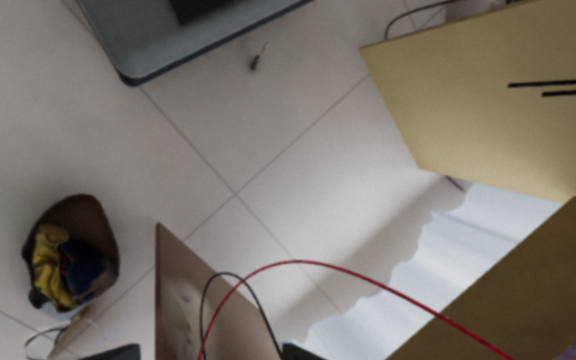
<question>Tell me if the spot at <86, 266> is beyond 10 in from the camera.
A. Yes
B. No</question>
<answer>A</answer>
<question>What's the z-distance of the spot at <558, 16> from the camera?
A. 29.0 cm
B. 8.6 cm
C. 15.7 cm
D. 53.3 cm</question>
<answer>D</answer>
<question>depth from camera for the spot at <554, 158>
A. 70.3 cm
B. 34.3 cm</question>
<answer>A</answer>
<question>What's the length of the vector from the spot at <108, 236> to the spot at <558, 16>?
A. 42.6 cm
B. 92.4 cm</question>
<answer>B</answer>
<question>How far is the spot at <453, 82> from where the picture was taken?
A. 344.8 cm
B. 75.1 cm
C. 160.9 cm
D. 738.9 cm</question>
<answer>B</answer>
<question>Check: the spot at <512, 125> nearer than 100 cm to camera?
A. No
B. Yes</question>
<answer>B</answer>
